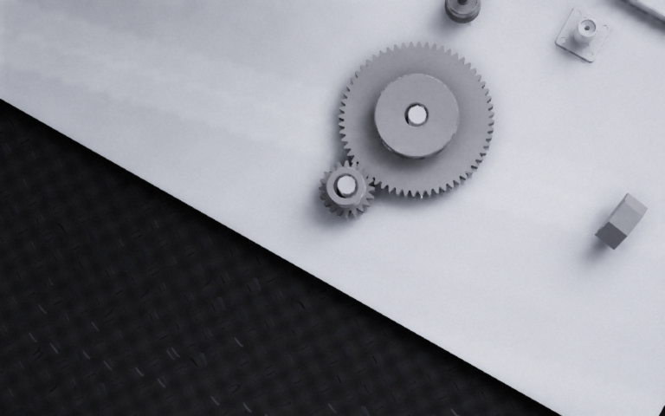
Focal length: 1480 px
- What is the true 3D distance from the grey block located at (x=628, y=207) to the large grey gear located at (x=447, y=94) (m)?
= 0.083
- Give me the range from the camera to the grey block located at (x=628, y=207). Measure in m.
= 0.574
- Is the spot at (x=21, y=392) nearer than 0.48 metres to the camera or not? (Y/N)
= N
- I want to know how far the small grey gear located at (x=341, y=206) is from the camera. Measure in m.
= 0.592
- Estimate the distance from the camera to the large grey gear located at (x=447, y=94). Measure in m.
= 0.587
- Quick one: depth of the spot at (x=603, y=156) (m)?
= 0.602
